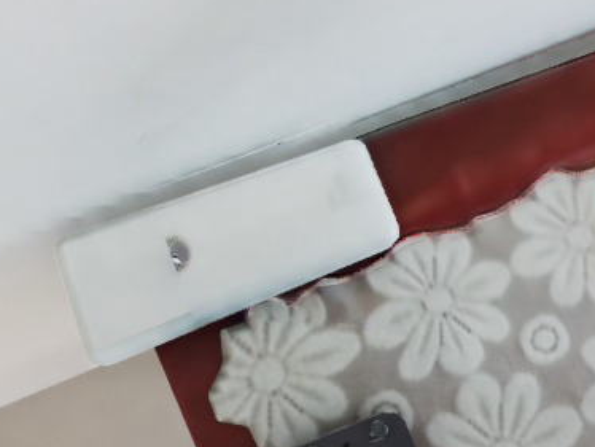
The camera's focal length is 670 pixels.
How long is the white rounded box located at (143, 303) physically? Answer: The maximum extent of the white rounded box located at (143, 303) is roughly 187 millimeters.
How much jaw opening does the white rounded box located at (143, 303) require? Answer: To grasp the white rounded box located at (143, 303), the gripper must open about 73 millimeters.
